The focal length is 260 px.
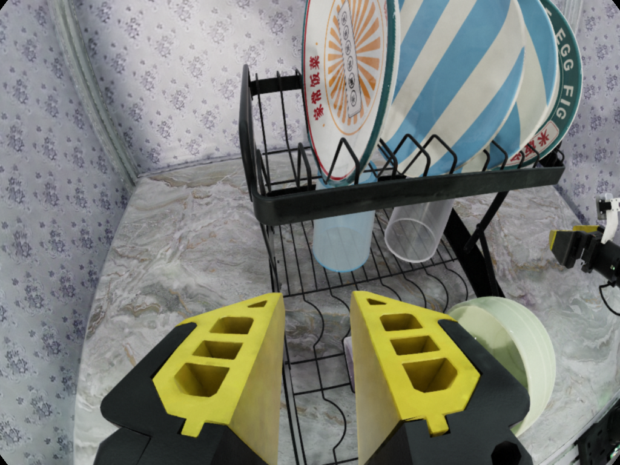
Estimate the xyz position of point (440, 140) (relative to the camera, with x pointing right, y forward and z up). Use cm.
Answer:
(8.0, 14.1, 5.6)

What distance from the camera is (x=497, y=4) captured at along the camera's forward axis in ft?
0.29

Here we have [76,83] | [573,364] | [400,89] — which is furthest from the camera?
[76,83]

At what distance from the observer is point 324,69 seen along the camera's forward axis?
216 mm

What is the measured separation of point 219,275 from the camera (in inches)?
15.19

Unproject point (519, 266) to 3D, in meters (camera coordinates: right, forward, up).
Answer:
(0.377, 0.365, -0.060)

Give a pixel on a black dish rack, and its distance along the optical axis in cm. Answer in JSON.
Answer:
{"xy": [456, 232], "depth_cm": 35.8}

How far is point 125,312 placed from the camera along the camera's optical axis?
341 mm

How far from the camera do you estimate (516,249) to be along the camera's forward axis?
38.9 centimetres

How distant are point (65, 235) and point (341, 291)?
1.690 feet

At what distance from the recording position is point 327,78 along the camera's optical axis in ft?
0.71

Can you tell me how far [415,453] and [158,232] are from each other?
20.52 inches

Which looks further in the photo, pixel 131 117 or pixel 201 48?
pixel 131 117

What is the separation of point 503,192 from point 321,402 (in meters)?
0.32

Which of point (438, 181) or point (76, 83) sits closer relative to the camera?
point (438, 181)

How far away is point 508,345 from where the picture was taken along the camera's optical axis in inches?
8.20

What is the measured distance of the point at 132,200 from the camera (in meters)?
0.52

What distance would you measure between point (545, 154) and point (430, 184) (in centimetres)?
12.7
